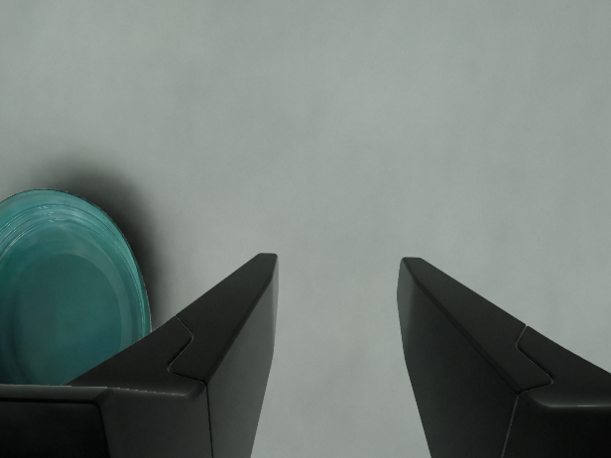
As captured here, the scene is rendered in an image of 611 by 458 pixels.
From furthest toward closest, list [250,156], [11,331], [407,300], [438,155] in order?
[11,331] > [250,156] > [438,155] > [407,300]

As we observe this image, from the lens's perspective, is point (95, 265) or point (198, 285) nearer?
point (198, 285)

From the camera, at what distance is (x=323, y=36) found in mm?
290

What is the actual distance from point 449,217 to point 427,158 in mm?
33

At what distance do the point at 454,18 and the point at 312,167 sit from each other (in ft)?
0.350

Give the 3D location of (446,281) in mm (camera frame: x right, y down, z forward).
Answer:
(25, 9, 92)

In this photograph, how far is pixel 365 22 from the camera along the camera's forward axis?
281 mm

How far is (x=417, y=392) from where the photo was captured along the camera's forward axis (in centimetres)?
9.3

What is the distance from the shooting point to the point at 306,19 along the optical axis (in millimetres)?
295

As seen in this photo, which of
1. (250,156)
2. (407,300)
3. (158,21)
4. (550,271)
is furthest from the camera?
(158,21)

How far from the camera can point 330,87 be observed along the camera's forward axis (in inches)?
11.29

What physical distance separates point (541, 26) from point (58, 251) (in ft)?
1.068

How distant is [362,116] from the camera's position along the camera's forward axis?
279 millimetres

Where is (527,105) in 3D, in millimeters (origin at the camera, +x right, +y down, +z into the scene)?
(107, -60, 247)

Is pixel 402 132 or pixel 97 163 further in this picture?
pixel 97 163

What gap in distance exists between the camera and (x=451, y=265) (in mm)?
256

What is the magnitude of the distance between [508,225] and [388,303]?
0.234ft

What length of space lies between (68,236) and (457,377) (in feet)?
1.081

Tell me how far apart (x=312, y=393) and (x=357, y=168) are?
126mm

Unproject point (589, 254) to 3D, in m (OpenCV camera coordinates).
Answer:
(0.130, 0.012, 0.233)

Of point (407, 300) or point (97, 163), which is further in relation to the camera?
point (97, 163)

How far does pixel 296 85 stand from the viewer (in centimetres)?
29.5

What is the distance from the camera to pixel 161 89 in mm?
333
